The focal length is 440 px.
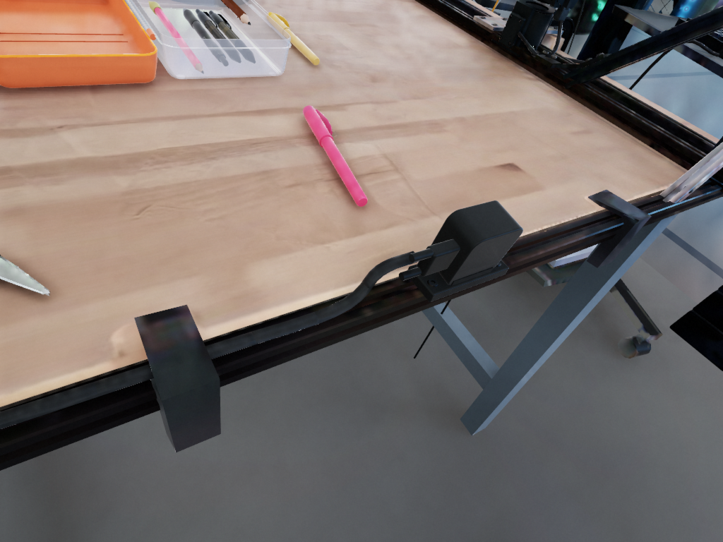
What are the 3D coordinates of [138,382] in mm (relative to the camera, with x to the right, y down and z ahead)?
(-105, 52, 208)

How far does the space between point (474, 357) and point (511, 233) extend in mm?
852

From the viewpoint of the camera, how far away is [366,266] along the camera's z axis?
30.0cm

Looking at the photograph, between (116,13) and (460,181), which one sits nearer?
(460,181)

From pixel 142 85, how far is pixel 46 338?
0.925 ft

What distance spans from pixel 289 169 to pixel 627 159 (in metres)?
0.406

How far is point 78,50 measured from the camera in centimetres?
42.1

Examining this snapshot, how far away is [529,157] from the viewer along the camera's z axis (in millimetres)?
470

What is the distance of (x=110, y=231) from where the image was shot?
0.897 feet

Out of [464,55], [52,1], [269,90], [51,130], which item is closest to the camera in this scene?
[51,130]

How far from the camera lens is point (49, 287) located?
23.7 cm

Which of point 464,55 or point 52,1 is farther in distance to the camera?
point 464,55

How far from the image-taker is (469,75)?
61.0 cm

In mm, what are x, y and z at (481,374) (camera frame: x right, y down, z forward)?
(291, 250, 1069)

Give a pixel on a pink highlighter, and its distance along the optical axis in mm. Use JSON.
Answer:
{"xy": [322, 127], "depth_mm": 394}

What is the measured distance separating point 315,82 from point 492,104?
22.4 centimetres

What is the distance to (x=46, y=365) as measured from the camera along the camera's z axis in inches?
8.16

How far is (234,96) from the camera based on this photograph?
0.427 meters
